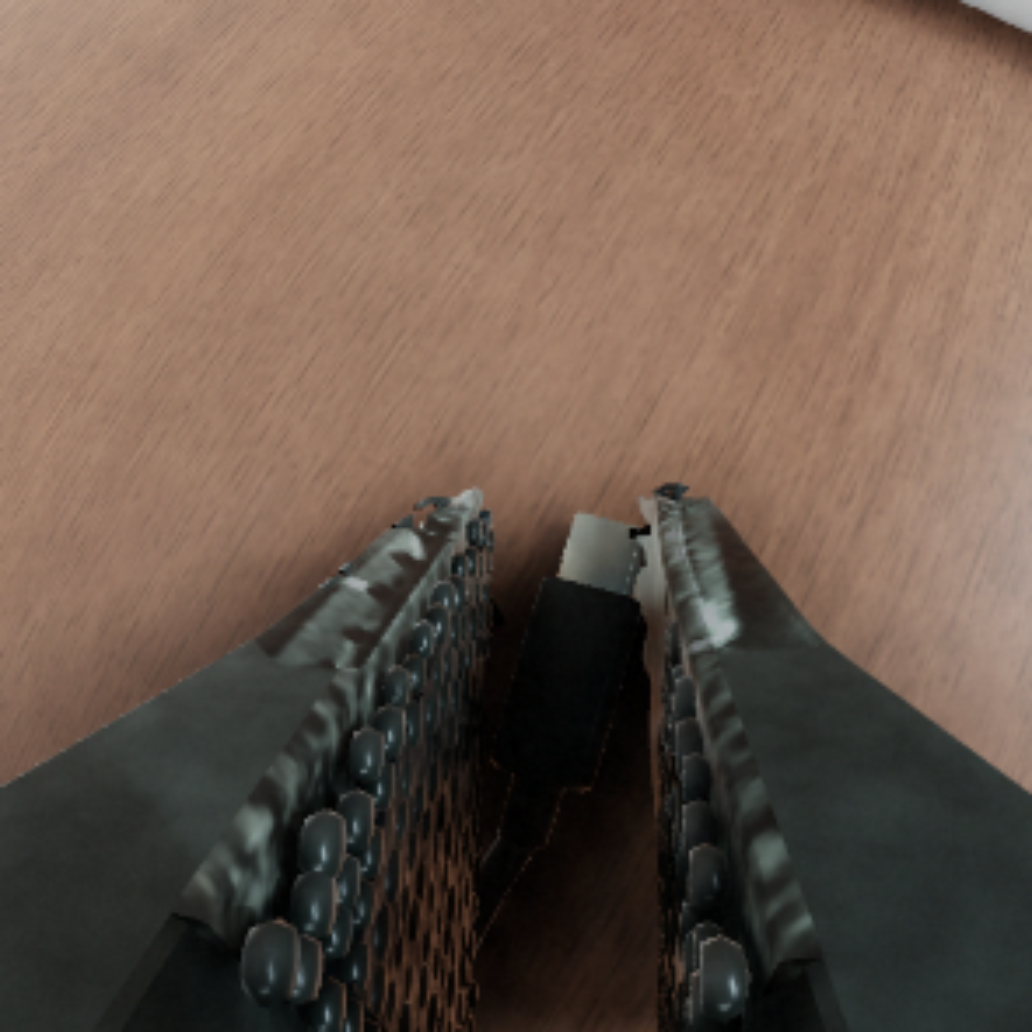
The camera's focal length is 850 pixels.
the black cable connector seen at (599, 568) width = 11 millimetres.
